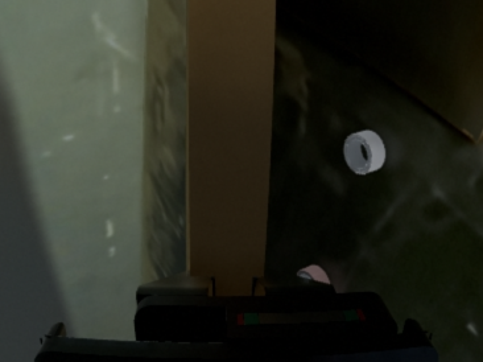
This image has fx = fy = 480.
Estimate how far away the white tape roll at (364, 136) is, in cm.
43.2
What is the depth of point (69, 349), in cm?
10.5
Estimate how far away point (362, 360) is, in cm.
10.4
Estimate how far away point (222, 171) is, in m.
0.137
